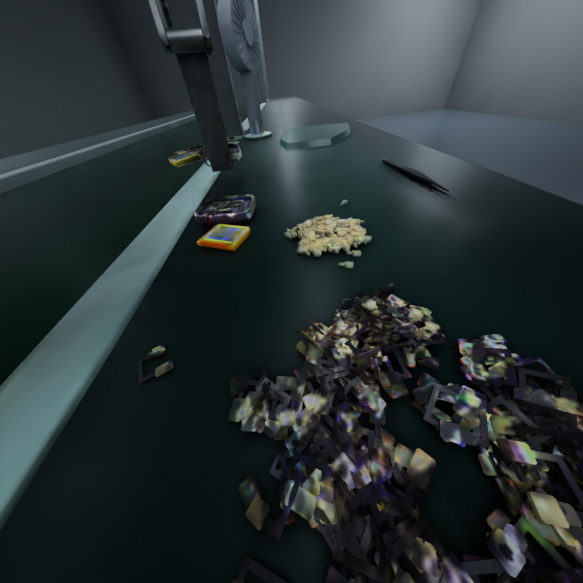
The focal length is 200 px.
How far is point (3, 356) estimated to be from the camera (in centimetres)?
11.7

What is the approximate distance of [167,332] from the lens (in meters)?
0.095

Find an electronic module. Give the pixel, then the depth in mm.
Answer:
[184, 156], 226 mm

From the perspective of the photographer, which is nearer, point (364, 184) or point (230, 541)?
point (230, 541)

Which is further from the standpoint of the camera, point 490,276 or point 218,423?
point 490,276

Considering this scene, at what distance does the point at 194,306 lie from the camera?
0.105 metres

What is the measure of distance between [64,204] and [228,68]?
0.422m

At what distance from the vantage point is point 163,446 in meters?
0.063

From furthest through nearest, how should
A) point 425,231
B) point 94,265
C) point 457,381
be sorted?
point 94,265
point 425,231
point 457,381

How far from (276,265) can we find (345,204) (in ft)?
0.315

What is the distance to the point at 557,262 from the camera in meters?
0.103

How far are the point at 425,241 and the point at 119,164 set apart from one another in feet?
2.281

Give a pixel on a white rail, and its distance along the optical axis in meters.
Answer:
(44,402), 0.076 meters

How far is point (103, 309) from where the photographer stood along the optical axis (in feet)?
0.359

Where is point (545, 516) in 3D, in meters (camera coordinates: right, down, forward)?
(0.054, 0.048, 0.042)

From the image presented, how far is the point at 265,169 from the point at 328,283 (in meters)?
0.242

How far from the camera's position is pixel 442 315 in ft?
0.287

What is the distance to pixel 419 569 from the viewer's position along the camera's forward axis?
1.62 inches

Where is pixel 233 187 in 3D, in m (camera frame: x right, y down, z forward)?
(-0.069, -0.123, 0.234)
